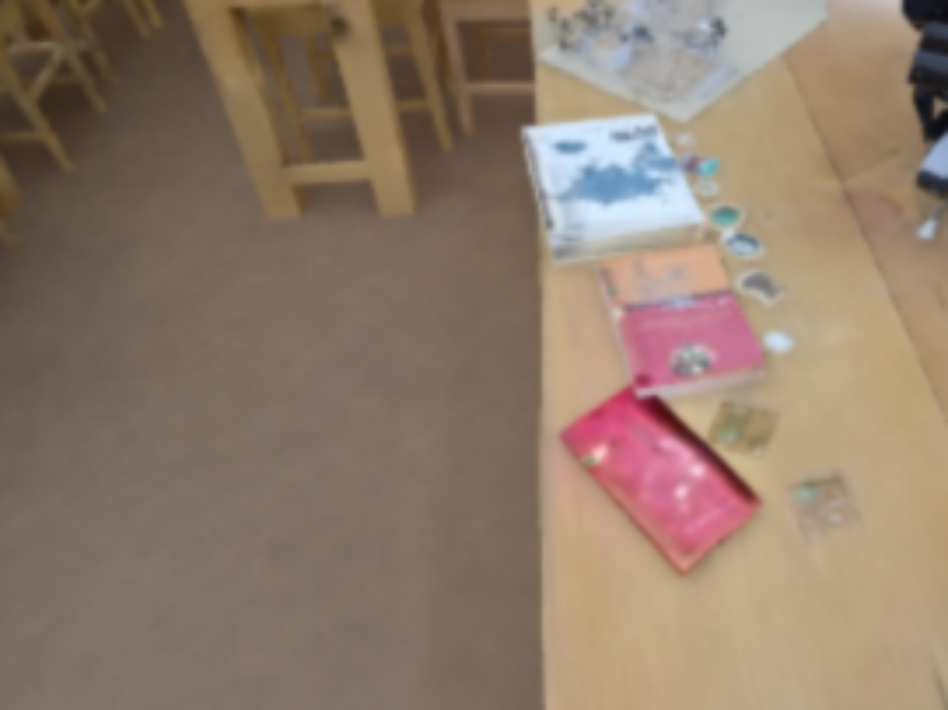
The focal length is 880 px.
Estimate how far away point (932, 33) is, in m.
1.007
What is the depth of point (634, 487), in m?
0.902
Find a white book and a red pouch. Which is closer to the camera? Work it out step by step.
White book: pixel (603, 194), depth ≈ 122.6 cm
Red pouch: pixel (683, 515), depth ≈ 87.5 cm
Compare the depths: 87.5 < 122.6
Closer to the camera: red pouch
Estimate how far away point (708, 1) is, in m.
1.705
